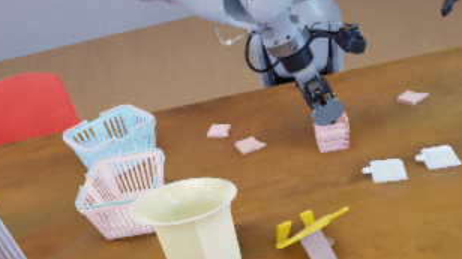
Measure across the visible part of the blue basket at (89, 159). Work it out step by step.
Physical span: about 16.7 cm
Edge pixels: (72, 147), (155, 120)
Span in pixels = sqrt((155 - 72)^2 + (147 - 120)^2) = 87 px
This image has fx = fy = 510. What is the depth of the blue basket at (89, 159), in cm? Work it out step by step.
Distance = focal length * physical span / span in pixels = 510 * 16.7 / 87 = 97.9 cm
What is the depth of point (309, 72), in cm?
88.5
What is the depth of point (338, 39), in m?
0.929
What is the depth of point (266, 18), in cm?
80.2
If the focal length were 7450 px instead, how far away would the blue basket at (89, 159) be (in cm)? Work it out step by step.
Distance = focal length * physical span / span in pixels = 7450 * 16.7 / 87 = 1430.1 cm
